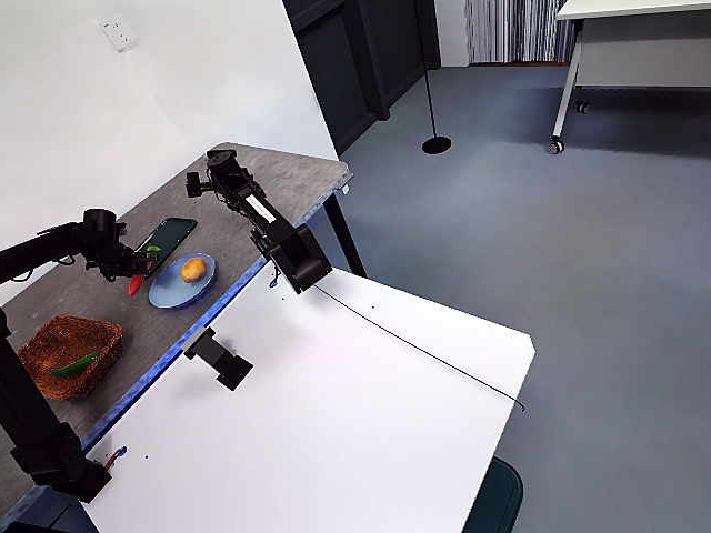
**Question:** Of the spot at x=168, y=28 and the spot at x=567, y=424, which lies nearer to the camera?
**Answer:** spot at x=567, y=424

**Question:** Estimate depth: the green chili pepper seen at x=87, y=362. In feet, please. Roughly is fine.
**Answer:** 3

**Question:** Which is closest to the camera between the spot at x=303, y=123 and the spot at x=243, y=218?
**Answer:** spot at x=243, y=218

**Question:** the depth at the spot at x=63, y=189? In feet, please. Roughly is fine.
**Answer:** 4

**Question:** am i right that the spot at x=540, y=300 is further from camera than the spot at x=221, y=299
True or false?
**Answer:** true

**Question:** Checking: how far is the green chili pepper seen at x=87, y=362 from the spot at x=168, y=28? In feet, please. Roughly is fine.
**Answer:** 4

